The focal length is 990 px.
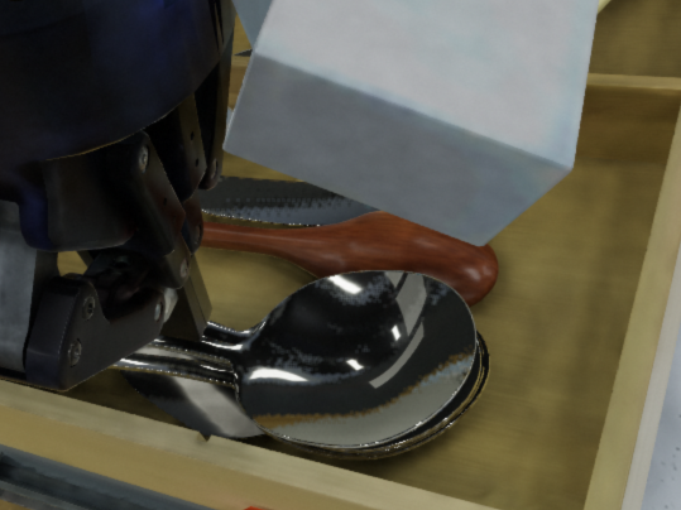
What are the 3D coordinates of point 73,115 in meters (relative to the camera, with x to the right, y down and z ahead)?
(-0.048, -0.025, 0.172)

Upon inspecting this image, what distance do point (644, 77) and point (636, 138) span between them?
0.078 ft

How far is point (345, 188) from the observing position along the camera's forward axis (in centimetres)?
12.6

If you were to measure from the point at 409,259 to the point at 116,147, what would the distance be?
0.438 ft

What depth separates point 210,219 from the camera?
367 mm

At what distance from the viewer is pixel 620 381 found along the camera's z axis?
0.25 metres

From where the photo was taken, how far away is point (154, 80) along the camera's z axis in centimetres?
17.6

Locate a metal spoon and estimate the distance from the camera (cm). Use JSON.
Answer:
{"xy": [295, 375], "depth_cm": 30.3}

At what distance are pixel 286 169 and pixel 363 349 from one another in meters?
0.18

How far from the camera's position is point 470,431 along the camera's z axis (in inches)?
11.55

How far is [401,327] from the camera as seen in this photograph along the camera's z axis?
0.30m

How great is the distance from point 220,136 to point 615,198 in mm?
134

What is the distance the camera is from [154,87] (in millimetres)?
177

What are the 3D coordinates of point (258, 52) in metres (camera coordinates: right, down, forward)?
(-0.009, -0.022, 0.108)

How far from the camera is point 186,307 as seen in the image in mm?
285
